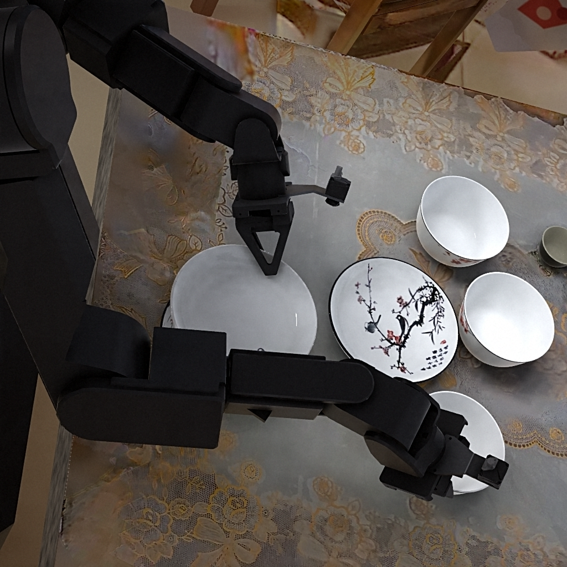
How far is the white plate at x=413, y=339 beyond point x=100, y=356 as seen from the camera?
Roughly 1.3 ft.
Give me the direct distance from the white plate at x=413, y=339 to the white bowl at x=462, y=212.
Roughly 0.7 ft.
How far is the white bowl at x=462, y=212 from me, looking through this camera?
Roughly 5.9 ft.
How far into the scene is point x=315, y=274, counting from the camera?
Roughly 5.6 ft.
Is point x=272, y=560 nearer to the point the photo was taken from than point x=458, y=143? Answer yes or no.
Yes.
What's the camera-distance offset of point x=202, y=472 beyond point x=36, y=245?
Roughly 1.1 ft.
